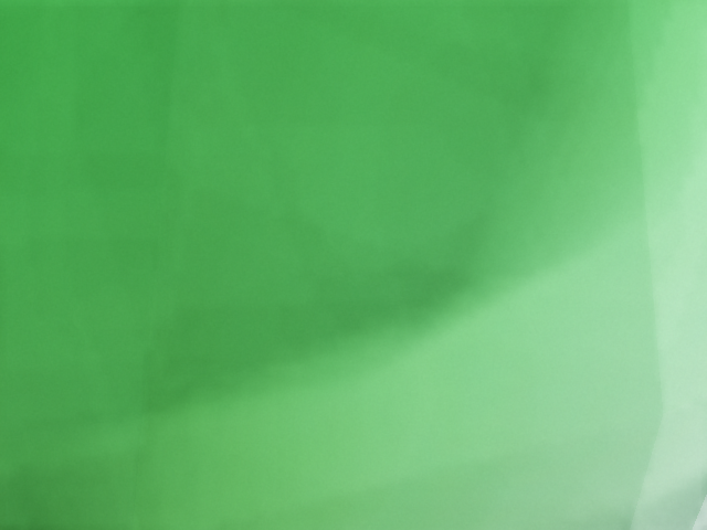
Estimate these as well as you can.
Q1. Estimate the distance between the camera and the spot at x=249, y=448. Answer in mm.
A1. 34 millimetres

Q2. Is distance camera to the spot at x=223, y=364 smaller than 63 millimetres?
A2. yes

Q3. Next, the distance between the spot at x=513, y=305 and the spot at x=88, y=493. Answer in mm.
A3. 23 millimetres

